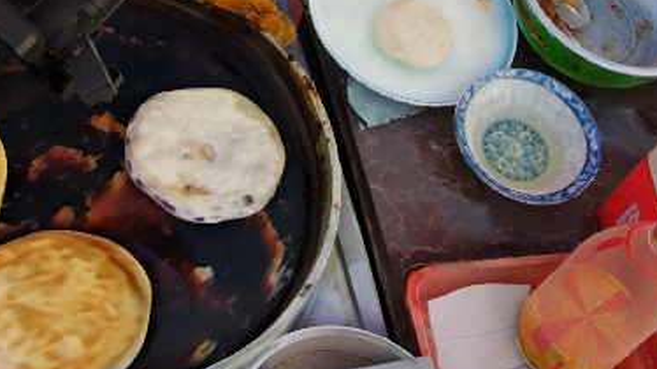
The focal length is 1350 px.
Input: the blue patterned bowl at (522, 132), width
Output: Just about 0.18 metres.
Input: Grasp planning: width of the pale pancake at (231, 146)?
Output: roughly 0.18 metres
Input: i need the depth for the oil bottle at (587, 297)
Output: It's 1.30 metres away.
